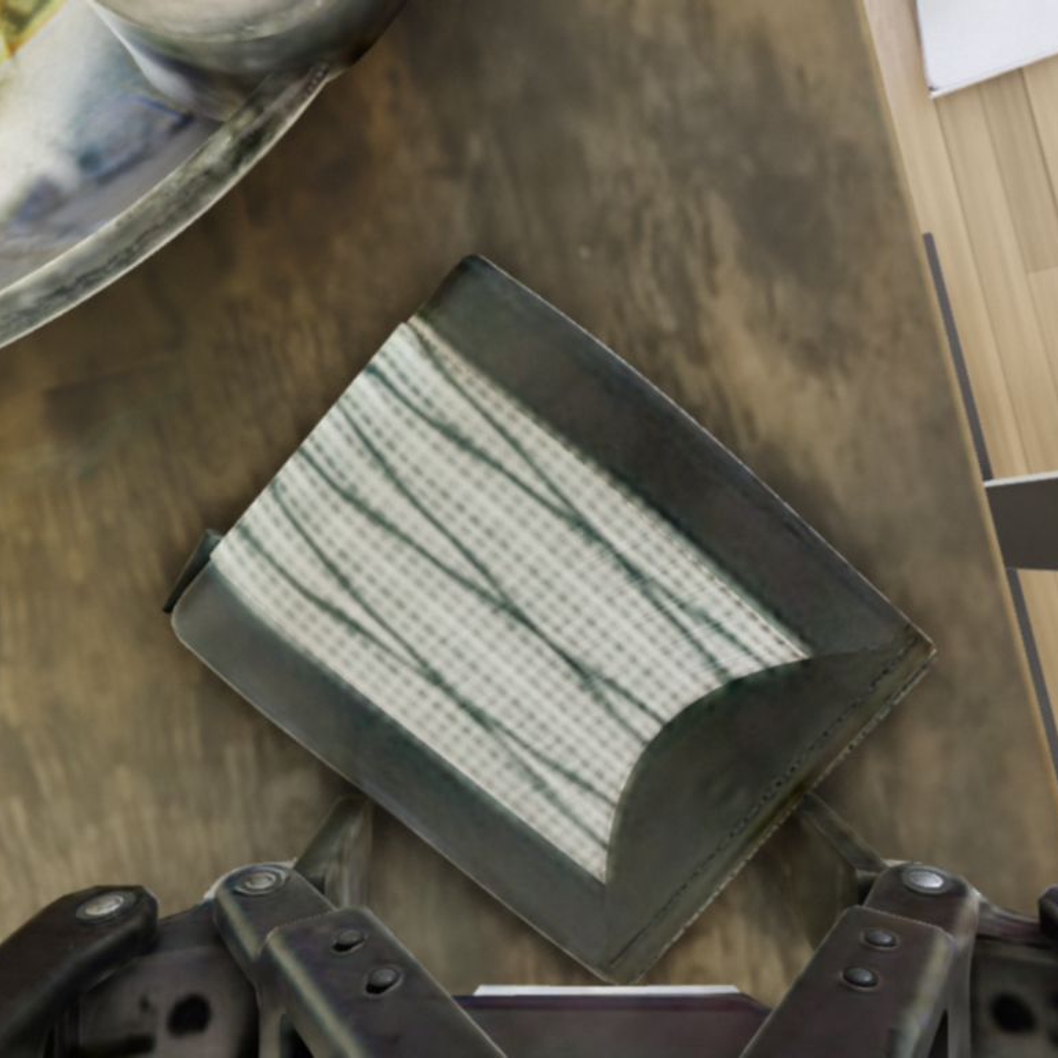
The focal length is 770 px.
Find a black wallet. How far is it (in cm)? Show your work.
Location: (568, 517)
Edge pixels: (321, 420), (768, 838)
Size in the image = sqrt((768 - 321)**2 + (838 - 420)**2) = 612 px
Actual size ~ 11.1 cm
Distance from the camera = focal length * actual size / size in the image = 770 * 11.1 / 612 = 14.0 cm
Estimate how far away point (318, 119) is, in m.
0.162
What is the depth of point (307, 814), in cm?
15.8
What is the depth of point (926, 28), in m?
0.926
